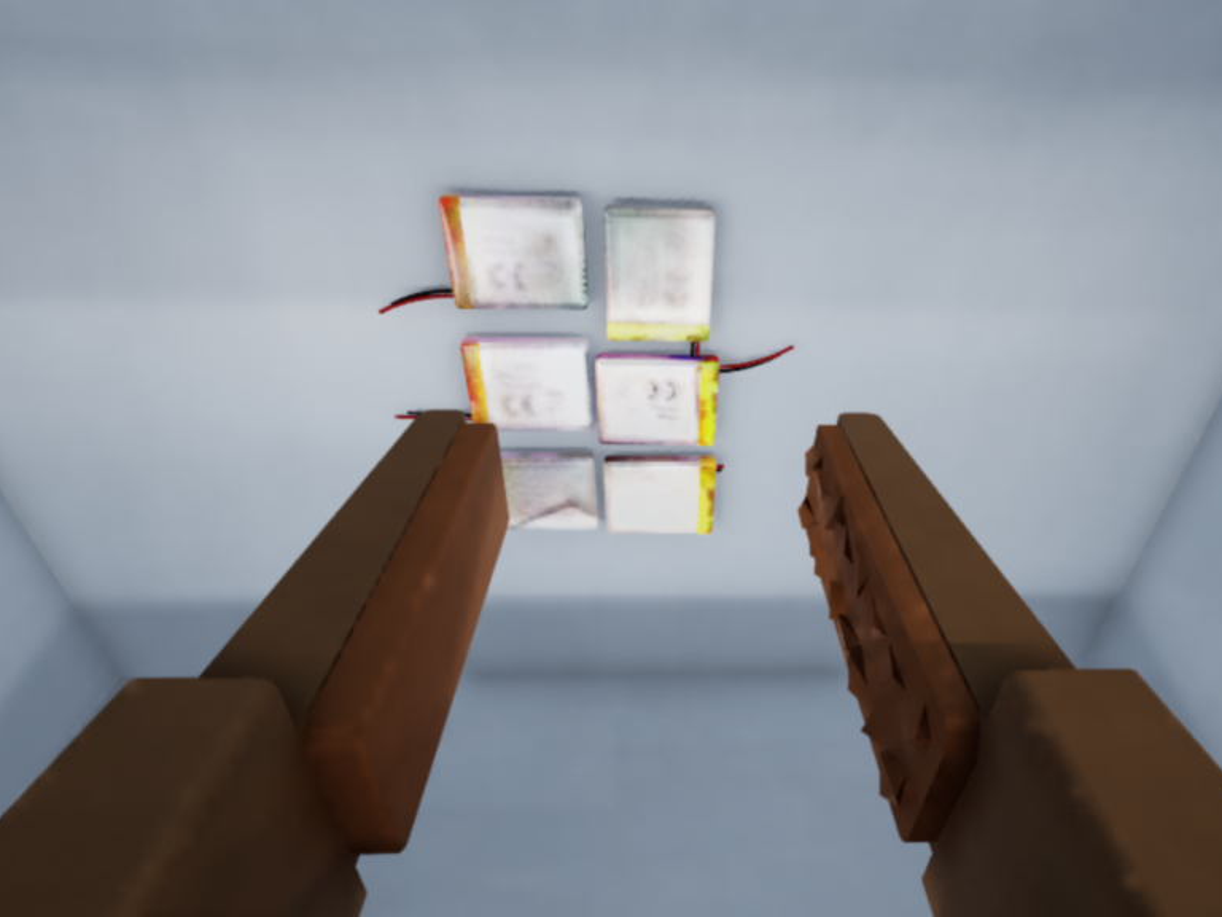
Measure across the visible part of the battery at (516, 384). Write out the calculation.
True size ≈ 2.7 cm
Endpoints: (466, 384), (591, 384)
Apparent size = 591 − 466 = 125 px
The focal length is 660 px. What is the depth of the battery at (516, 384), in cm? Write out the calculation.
Distance = focal length × true size / apparent size = 660 × 2.7 / 125 = 14.3 cm
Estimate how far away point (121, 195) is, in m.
0.126
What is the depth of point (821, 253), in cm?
13.7
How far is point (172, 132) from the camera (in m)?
0.121
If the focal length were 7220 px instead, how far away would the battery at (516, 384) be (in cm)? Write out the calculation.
Distance = focal length × true size / apparent size = 7220 × 2.7 / 125 = 156.0 cm
